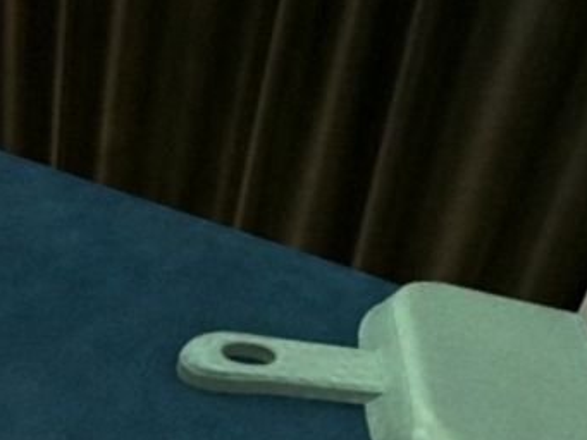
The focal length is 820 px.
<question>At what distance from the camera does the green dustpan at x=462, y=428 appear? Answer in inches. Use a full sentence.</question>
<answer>Along the camera's viewing axis, the green dustpan at x=462, y=428 is 12.8 inches out.</answer>
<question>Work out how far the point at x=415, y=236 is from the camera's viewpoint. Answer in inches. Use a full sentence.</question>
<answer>The depth of the point at x=415, y=236 is 23.5 inches.</answer>
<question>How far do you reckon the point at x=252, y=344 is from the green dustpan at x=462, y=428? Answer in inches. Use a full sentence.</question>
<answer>Going straight from the point at x=252, y=344 to the green dustpan at x=462, y=428 covers 3.8 inches.</answer>
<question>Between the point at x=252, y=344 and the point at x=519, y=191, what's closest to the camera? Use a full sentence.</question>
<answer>Of the point at x=252, y=344 and the point at x=519, y=191, the shallower in depth is the point at x=252, y=344.</answer>
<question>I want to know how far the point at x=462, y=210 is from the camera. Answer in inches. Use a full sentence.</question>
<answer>The point at x=462, y=210 sits 22.8 inches from the camera.</answer>
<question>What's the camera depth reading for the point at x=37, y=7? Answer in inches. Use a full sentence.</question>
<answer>The point at x=37, y=7 has a depth from the camera of 22.6 inches.</answer>
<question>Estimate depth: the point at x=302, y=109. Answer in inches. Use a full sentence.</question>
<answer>The camera sees the point at x=302, y=109 at a depth of 22.4 inches.</answer>
